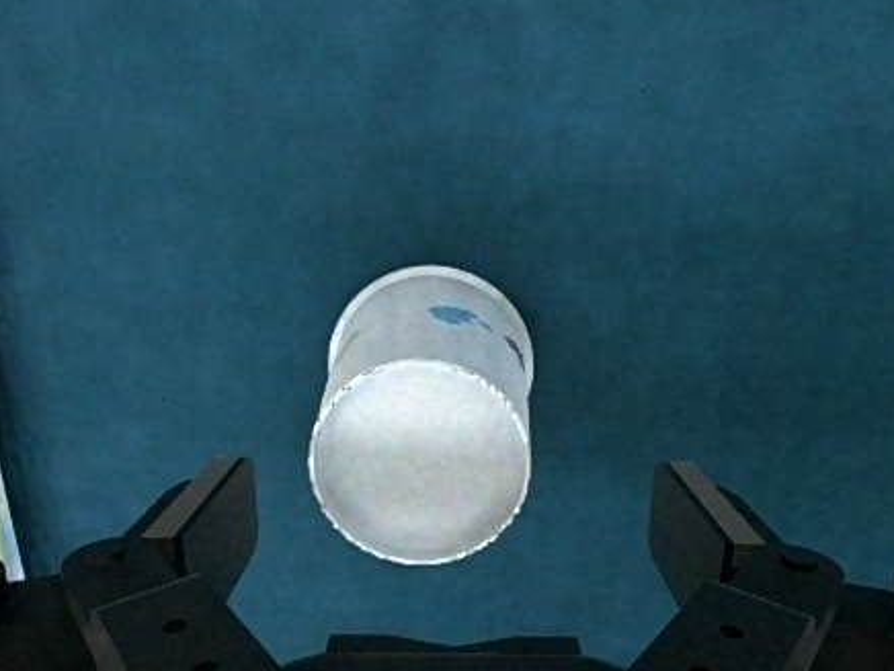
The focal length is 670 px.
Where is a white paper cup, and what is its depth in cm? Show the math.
Position in the image: (417, 497)
Endpoints: (319, 412), (528, 416)
Apparent span = sqrt((528 - 319)**2 + (416 - 412)**2) = 209 px
Actual span ~ 4.9 cm
Depth = focal length * actual span / apparent span = 670 * 4.9 / 209 = 15.7 cm
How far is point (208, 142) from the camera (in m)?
0.219
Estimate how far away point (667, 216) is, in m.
0.227
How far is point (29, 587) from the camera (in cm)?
9.7
